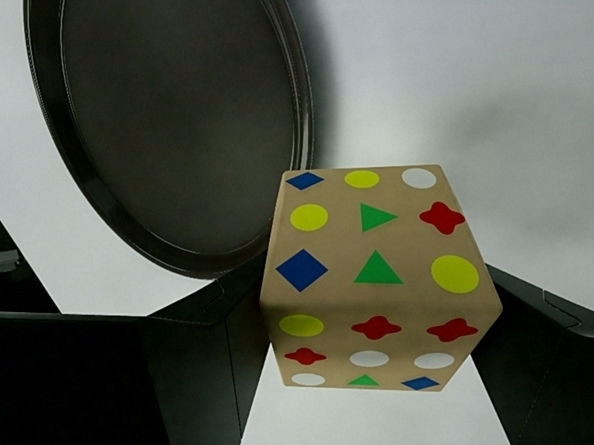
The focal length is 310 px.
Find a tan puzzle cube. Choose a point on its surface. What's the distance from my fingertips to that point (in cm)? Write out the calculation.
Where the fingertips would meet: pixel (359, 260), depth ≈ 11.1 cm
Tan puzzle cube: pixel (390, 248), depth ≈ 7.9 cm
Forward = object depth - fingertip depth = 7.9 - 11.1 = -3.2 cm
Right of the fingertips ≈ 0.5 cm
Down from the fingertips ≈ -0.7 cm
Total distance = √(forward² + right² + down²) = √((-3.2)² + 0.5² + (-0.7)²) = 3.3 cm
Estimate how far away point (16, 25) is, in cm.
27.4
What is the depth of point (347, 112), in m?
0.179
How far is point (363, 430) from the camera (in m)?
0.279
